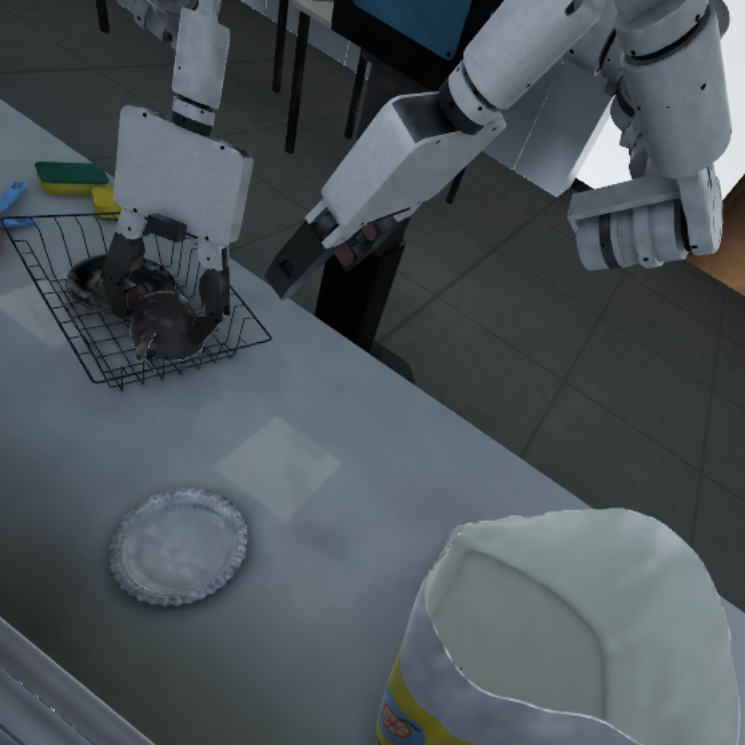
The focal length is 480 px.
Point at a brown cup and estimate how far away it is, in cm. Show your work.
Location: (167, 318)
Edge pixels: (154, 292), (173, 360)
Size in the image = sqrt((173 - 154)^2 + (360 - 292)^2) = 71 px
Physical size: about 10.3 cm
Depth = focal length * physical size / size in the image = 480 * 10.3 / 71 = 69.6 cm
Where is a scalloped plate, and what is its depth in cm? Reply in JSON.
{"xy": [198, 528], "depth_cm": 62.7}
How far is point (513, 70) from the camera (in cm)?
35.1
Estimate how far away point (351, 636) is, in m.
0.616
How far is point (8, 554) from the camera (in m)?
0.543
